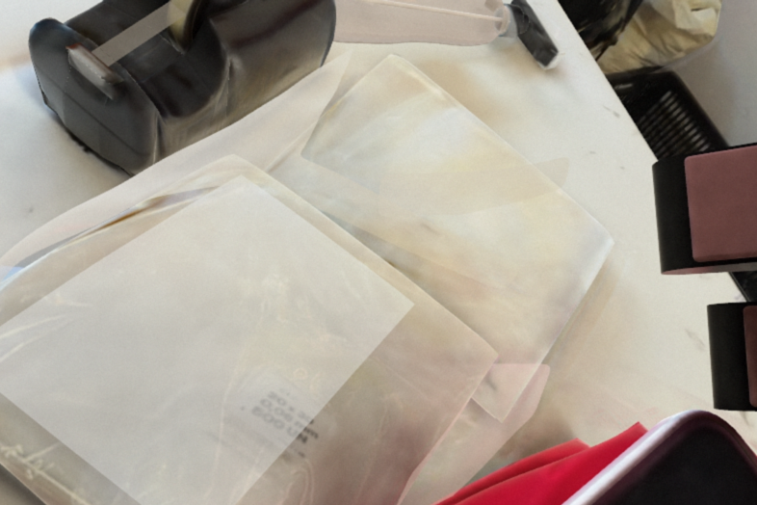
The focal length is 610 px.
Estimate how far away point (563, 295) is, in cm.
43.7
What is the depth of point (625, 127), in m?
0.626
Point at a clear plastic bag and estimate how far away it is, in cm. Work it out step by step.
Location: (185, 394)
Edges: (76, 453), (292, 210)
Apparent size = sqrt((292 - 76)^2 + (453 - 210)^2) = 325 px
Real size: about 15.5 cm
Depth = focal length * real size / apparent size = 610 * 15.5 / 325 = 29.1 cm
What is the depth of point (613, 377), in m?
0.467
